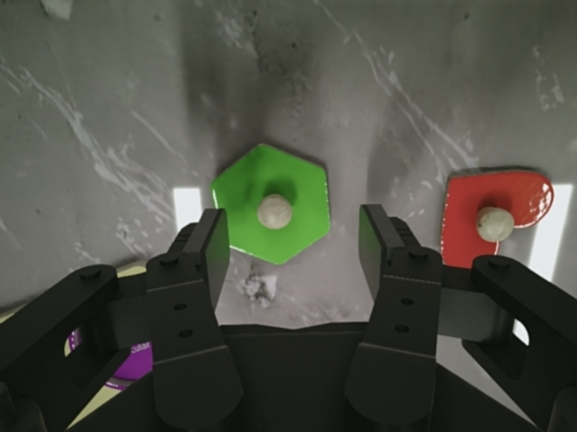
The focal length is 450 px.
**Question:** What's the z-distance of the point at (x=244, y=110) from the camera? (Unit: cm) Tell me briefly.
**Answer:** The depth is 16.4 cm.

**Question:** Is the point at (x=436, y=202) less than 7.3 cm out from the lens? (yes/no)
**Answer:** no

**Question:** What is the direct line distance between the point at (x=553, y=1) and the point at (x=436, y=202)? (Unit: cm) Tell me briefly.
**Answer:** Around 7.8 cm.

